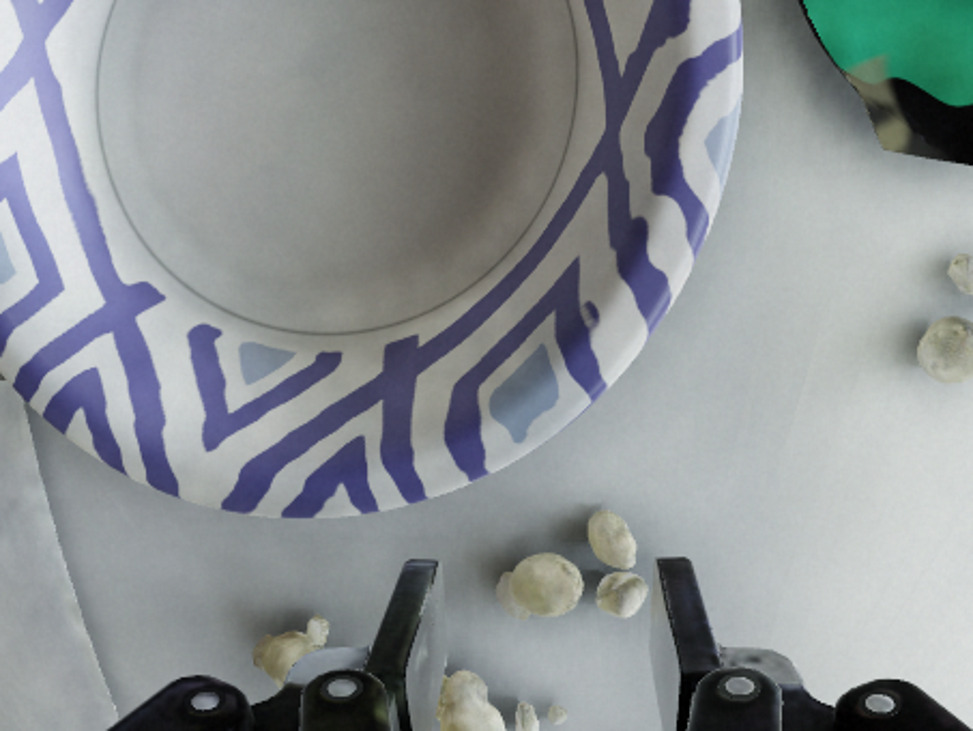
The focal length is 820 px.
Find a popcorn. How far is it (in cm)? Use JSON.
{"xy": [529, 590], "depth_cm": 15.6}
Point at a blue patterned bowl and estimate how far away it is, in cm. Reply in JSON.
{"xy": [267, 7], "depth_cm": 14.5}
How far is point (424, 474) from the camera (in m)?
0.126
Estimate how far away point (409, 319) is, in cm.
15.4
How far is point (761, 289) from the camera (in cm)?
15.6
